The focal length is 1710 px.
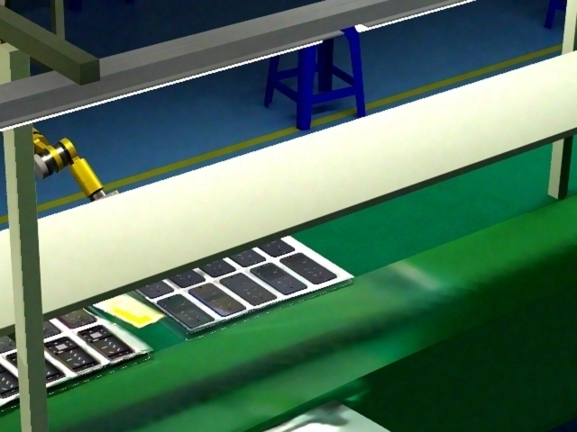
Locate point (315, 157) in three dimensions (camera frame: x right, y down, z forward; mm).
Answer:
(65, -140, 4066)

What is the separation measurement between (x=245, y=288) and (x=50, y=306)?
3.494ft

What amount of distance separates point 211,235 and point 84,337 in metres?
0.65

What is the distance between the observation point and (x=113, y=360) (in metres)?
4.08

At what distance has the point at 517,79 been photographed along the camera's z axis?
4.52 metres

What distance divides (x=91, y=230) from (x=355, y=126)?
829 millimetres

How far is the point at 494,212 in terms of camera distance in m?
4.86

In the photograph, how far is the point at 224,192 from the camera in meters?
3.89

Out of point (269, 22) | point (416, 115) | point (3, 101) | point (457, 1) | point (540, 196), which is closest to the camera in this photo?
point (3, 101)

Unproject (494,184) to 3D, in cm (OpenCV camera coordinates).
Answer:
(60.5, -9.4, 503.0)

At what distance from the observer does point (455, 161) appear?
4059mm

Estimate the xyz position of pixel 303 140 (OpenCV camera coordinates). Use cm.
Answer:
(3.6, -18.2, 414.6)

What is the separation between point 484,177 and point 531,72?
1.881 feet

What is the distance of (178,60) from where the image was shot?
9.901ft

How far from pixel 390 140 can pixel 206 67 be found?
3.841ft

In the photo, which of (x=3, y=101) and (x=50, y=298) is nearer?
(x=3, y=101)

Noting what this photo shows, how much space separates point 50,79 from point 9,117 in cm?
11.5

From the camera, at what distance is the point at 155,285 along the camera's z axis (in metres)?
4.42

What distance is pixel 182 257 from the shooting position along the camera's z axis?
360.7cm

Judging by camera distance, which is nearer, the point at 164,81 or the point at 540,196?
the point at 164,81

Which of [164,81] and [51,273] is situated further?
[51,273]

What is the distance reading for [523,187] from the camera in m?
5.01

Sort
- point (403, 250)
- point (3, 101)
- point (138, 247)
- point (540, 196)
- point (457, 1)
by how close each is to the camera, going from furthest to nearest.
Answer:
point (540, 196) > point (403, 250) > point (138, 247) > point (457, 1) > point (3, 101)
